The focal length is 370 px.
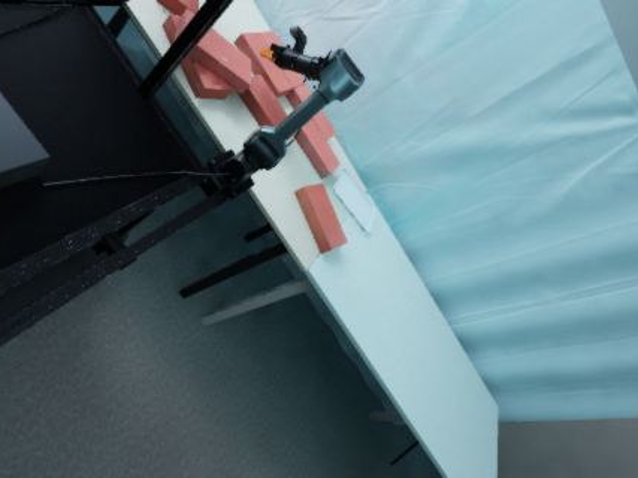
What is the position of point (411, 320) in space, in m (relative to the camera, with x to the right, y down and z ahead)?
(0.398, 0.353, 1.632)

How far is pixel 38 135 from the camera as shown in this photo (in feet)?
2.332

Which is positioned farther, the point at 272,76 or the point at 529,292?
the point at 529,292

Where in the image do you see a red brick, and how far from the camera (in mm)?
(205, 90), 1060 mm

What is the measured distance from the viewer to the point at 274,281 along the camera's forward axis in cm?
214.3

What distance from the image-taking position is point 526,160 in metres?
1.476

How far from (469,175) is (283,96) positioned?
0.834 m

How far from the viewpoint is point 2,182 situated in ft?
2.022

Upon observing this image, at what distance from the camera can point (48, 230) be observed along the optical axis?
2.191 feet

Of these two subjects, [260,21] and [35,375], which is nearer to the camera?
[35,375]

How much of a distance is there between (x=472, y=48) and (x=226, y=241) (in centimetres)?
139.8

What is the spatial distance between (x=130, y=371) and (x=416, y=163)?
1437 mm

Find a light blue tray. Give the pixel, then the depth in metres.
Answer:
(350, 196), 1.594 metres

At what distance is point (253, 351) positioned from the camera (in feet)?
6.084

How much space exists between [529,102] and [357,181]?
704mm

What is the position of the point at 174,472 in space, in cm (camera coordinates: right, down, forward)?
(-55.3, 88.8, 137.4)

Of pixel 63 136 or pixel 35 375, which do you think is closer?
pixel 63 136

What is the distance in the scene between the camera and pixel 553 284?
167.5 cm

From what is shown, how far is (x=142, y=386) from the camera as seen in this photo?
1391mm
